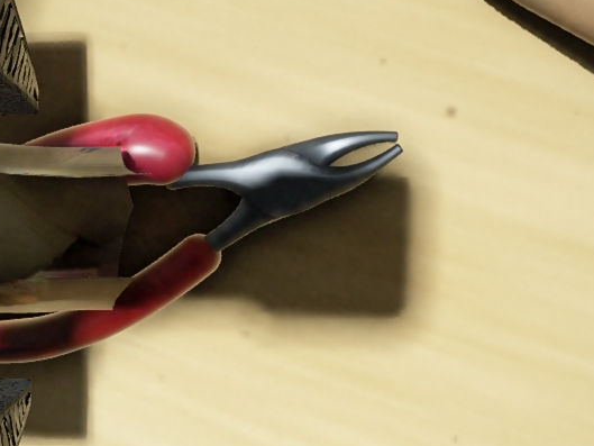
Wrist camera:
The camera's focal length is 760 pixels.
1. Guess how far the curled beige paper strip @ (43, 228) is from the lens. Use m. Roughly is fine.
Roughly 0.21 metres
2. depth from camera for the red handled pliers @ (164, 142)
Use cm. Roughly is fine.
Roughly 21 centimetres
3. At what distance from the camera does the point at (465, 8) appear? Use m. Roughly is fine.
Roughly 0.22 metres
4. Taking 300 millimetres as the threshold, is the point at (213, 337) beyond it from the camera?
No
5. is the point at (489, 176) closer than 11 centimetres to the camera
No
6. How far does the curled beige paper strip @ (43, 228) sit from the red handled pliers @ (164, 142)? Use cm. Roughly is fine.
Roughly 4 centimetres
